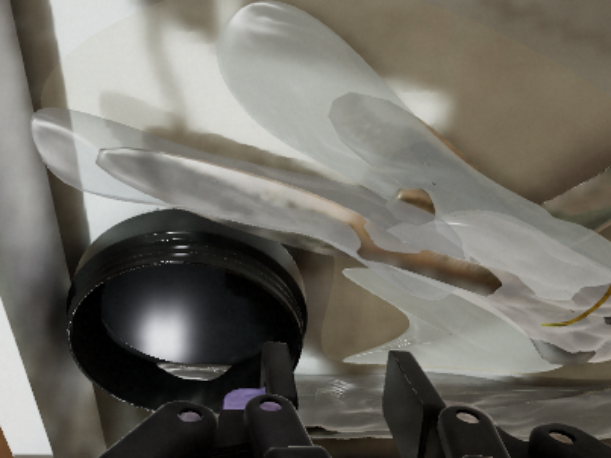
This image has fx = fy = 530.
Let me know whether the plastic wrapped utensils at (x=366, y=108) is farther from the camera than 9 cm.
Yes.

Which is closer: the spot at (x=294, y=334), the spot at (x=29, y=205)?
spot at (x=29, y=205)

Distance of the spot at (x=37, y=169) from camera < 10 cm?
No.

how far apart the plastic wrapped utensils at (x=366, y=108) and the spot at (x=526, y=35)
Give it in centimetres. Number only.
5.1

